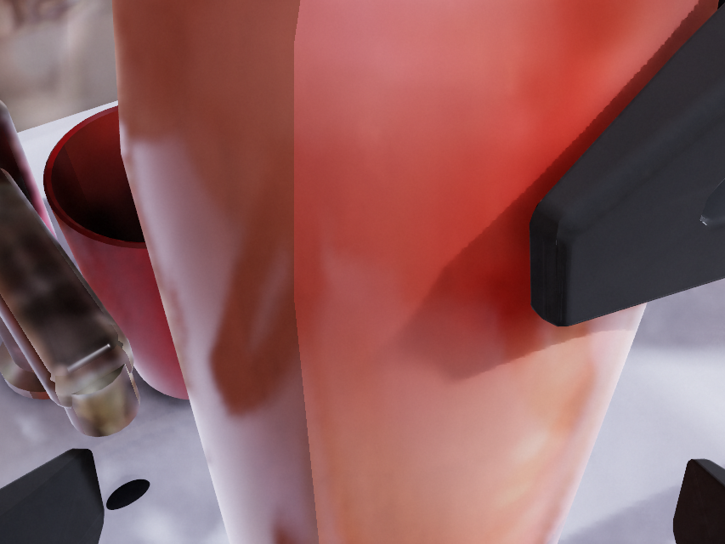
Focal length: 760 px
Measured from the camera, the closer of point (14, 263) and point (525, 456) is point (525, 456).
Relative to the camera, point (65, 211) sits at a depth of 11 inches.
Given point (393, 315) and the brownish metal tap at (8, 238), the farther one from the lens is the brownish metal tap at (8, 238).
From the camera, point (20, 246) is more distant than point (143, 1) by 7 inches.
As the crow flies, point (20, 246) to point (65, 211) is 2 inches.
